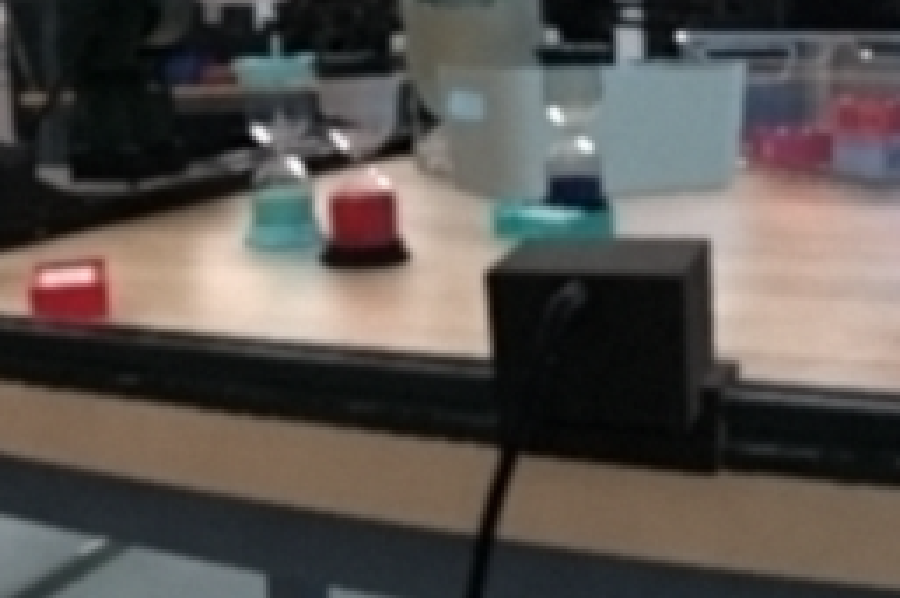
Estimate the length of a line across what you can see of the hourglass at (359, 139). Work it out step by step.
True size ≈ 10.1 cm
Opposite edges: (355, 56), (366, 269)
Size in pixels = √((366 − 355)² + (269 − 56)²) = 213 px
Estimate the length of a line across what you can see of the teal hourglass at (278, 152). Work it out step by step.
True size ≈ 10.2 cm
Opposite edges: (273, 60), (284, 251)
Size in pixels = √((284 − 273)² + (251 − 60)²) = 191 px
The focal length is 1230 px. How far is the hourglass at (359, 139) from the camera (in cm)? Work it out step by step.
Depth = focal length × true size ÷ size in pixels = 1230 × 10.1 ÷ 213 = 58.3 cm
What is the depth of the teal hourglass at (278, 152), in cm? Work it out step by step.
Depth = focal length × true size ÷ size in pixels = 1230 × 10.2 ÷ 191 = 65.7 cm
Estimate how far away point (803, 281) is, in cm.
51.4
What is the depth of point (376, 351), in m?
0.35
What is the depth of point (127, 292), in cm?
56.8
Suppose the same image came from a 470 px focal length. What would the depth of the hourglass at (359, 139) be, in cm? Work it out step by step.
Depth = focal length × true size ÷ size in pixels = 470 × 10.1 ÷ 213 = 22.3 cm
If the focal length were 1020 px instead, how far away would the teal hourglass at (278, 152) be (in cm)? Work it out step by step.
Depth = focal length × true size ÷ size in pixels = 1020 × 10.2 ÷ 191 = 54.5 cm
